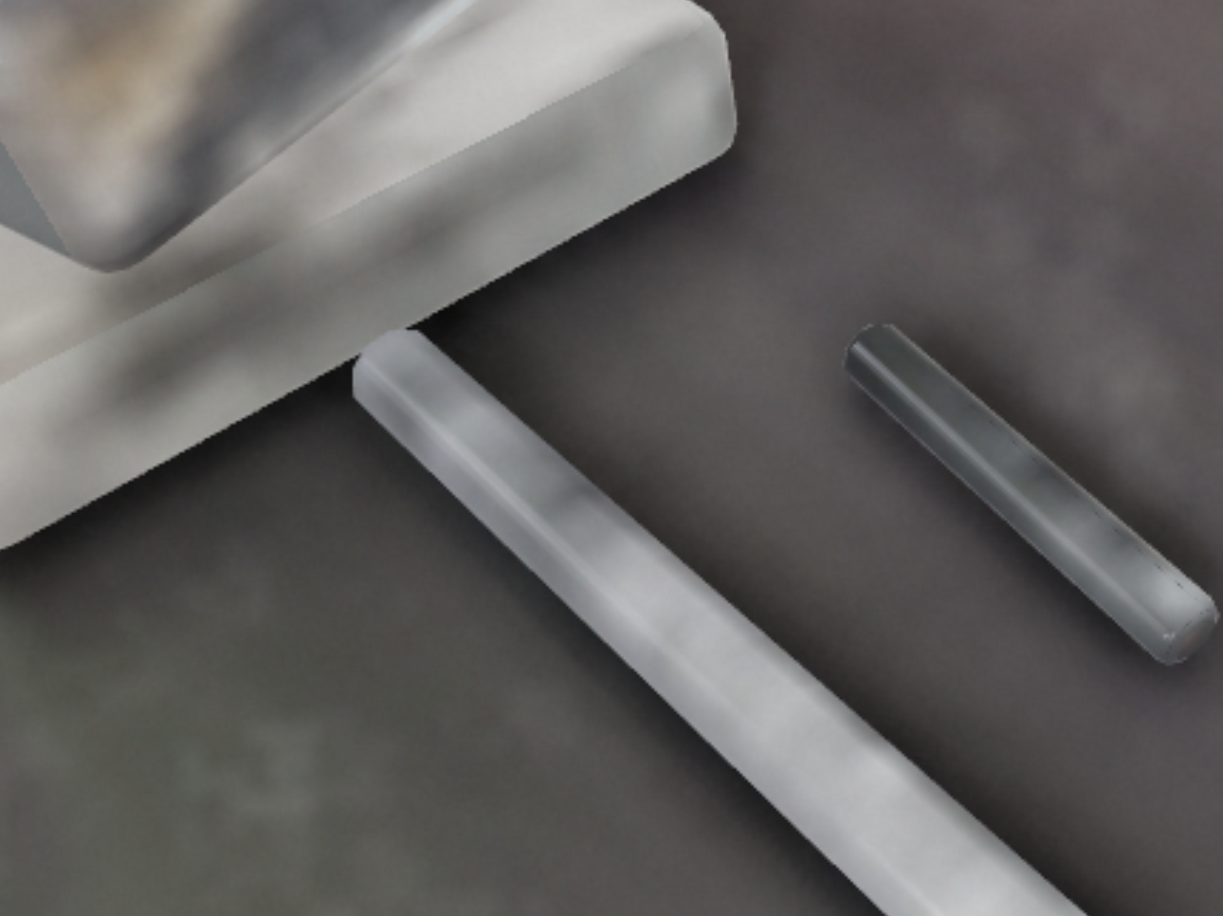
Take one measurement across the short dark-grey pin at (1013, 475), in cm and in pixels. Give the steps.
Physical size ~ 2.9 cm
Edge pixels: (856, 334), (1202, 645)
Apparent size = sqrt((1202 - 856)**2 + (645 - 334)**2) = 465 px
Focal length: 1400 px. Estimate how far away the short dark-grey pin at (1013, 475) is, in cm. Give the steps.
Distance = focal length * physical size / apparent size = 1400 * 2.9 / 465 = 8.7 cm
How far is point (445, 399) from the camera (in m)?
0.091
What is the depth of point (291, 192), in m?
0.098
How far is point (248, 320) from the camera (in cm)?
9.4
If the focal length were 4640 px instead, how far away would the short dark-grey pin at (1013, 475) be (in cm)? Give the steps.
Distance = focal length * physical size / apparent size = 4640 * 2.9 / 465 = 28.9 cm
